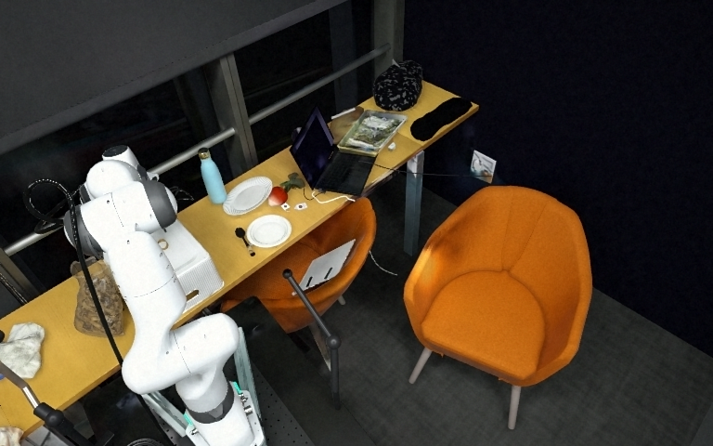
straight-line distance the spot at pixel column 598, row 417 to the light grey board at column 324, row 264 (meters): 1.36
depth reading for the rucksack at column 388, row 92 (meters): 2.41
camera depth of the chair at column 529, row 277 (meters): 2.05
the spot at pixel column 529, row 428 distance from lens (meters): 2.11
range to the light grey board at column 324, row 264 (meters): 2.04
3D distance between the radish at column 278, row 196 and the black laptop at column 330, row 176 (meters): 0.27
